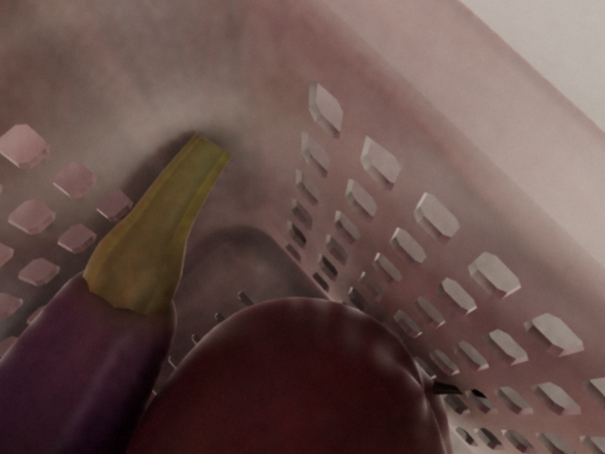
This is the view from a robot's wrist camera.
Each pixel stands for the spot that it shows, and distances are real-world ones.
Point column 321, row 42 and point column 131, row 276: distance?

About 0.060 meters.

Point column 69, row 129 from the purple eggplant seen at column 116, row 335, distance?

About 0.038 meters.

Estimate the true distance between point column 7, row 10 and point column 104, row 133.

About 0.029 meters.

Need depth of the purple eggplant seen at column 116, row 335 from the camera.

About 0.103 meters.

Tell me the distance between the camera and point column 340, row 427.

About 0.090 meters.

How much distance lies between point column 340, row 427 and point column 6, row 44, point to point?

About 0.076 meters.

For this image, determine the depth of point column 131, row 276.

About 0.103 meters.

